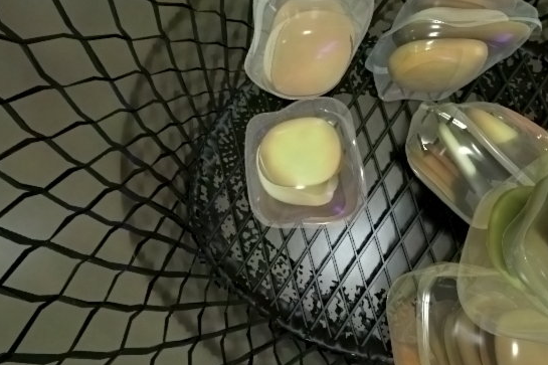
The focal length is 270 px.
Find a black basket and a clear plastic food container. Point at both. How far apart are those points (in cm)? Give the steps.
Black basket: at (312, 333), depth ≈ 9.9 cm
Clear plastic food container: at (307, 152), depth ≈ 7.8 cm
Offset across the image ≈ 6.5 cm
Depth offset = 9.9 - 7.8 = 2.1 cm
Straight-line distance = √(offset across the image² + depth offset²) = √(6.5² + 2.1²) = 6.8 cm
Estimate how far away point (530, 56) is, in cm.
9.8
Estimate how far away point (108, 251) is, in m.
0.120
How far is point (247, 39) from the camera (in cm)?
10.1
